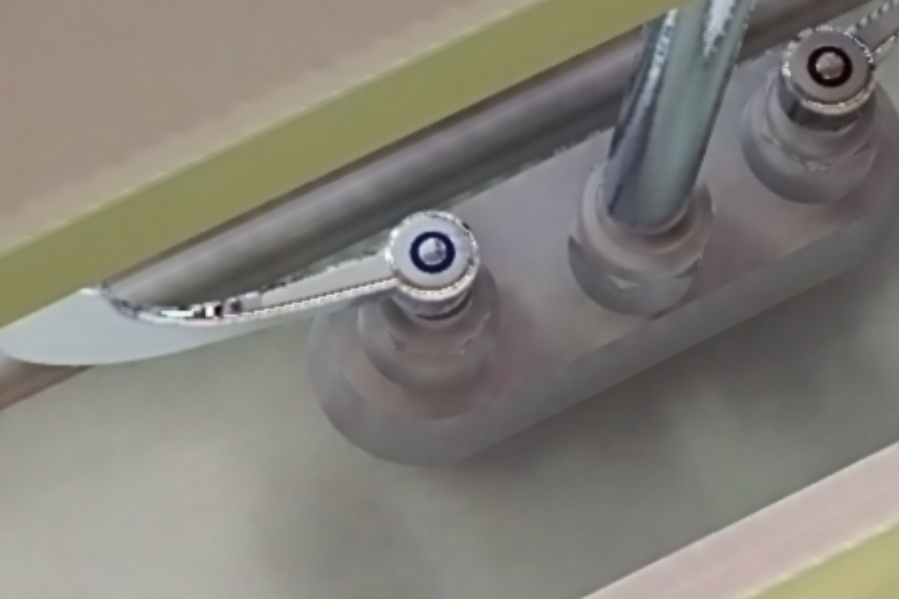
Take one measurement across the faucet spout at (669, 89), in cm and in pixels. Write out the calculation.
Physical size ≈ 2.0 cm
Endpoints: (628, 76), (719, 106)
Size in the image = √((719 - 628)² + (106 - 76)²) = 96 px
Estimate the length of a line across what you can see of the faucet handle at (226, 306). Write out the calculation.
Physical size ≈ 10.8 cm
Endpoints: (7, 354), (479, 252)
Size in the image = √((479 - 7)² + (354 - 252)²) = 483 px
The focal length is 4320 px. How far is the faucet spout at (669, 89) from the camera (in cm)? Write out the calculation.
Depth = focal length · physical size / size in the image = 4320 · 2.0 / 96 = 90.0 cm
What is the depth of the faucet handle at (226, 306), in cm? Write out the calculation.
Depth = focal length · physical size / size in the image = 4320 · 10.8 / 483 = 96.6 cm
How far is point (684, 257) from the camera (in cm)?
97.4
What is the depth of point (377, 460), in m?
1.01
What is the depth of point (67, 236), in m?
0.49
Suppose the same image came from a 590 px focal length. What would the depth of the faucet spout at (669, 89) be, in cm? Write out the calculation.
Depth = focal length · physical size / size in the image = 590 · 2.0 / 96 = 12.3 cm
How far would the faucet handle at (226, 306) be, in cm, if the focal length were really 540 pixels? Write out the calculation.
Depth = focal length · physical size / size in the image = 540 · 10.8 / 483 = 12.1 cm
